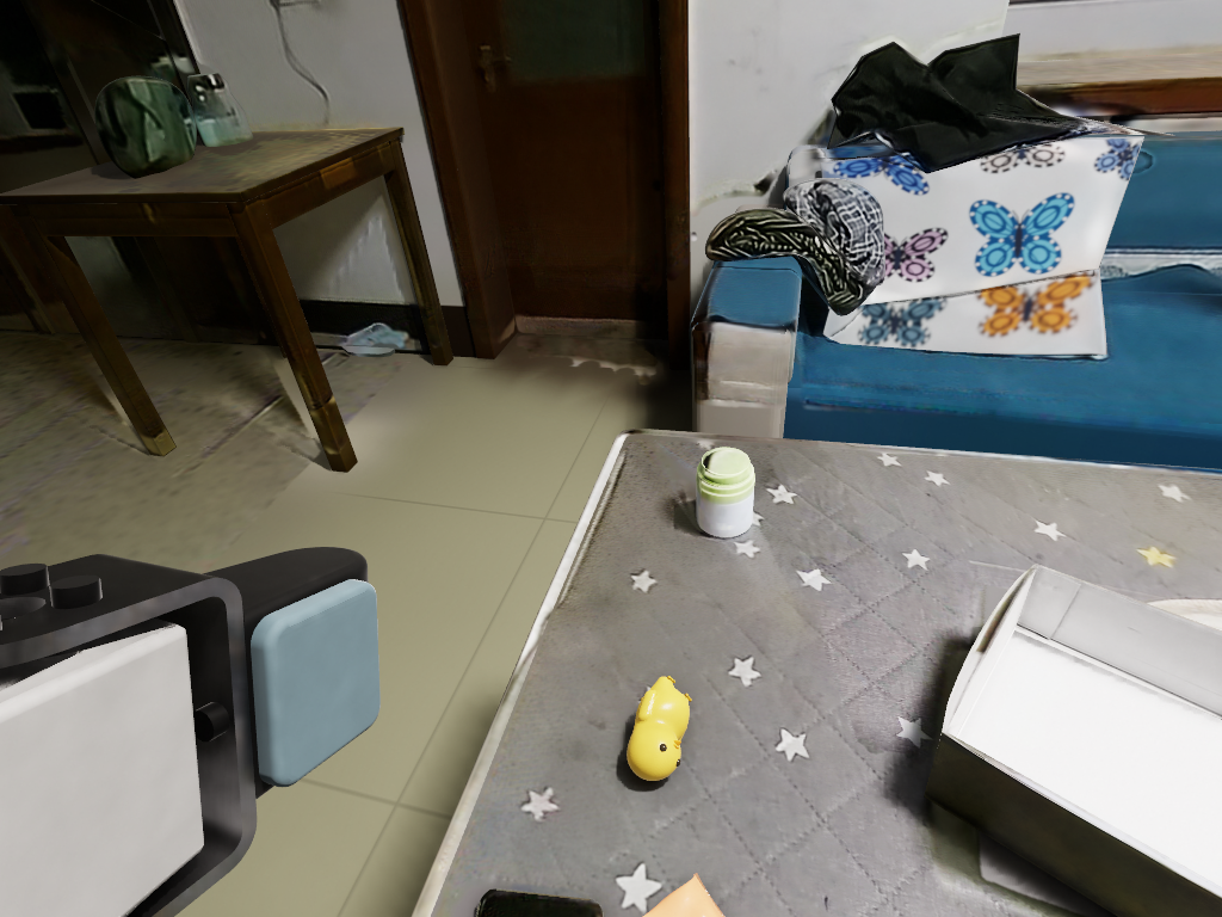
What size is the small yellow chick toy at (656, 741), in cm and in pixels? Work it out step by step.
Real size ≈ 7.3 cm
Edge pixels: (649, 780), (668, 675)
Size in the image = √((668 − 649)² + (780 − 675)²) = 107 px
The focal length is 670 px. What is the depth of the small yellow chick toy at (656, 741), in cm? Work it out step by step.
Depth = focal length × real size ÷ size in the image = 670 × 7.3 ÷ 107 = 45.7 cm
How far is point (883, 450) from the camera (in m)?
0.75
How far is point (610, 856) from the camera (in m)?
0.43
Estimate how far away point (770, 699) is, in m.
0.51
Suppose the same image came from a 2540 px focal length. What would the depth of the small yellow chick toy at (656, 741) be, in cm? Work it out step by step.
Depth = focal length × real size ÷ size in the image = 2540 × 7.3 ÷ 107 = 173.3 cm
